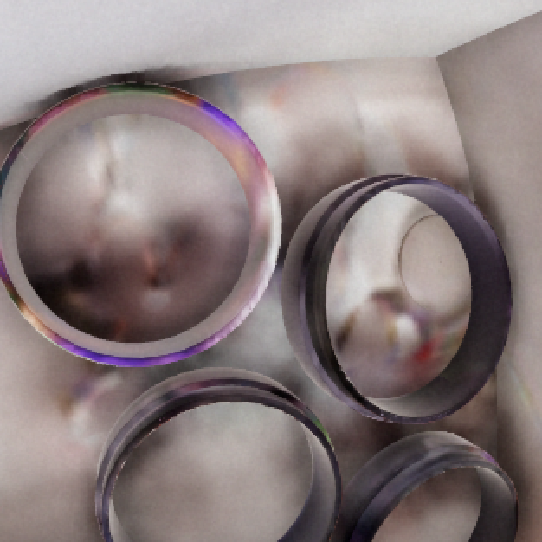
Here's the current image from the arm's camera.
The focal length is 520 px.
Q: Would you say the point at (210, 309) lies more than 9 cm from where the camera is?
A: yes
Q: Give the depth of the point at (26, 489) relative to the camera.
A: about 13.2 cm
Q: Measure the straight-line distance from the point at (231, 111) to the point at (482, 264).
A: about 9.0 cm
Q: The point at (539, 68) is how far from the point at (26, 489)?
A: about 19.2 cm
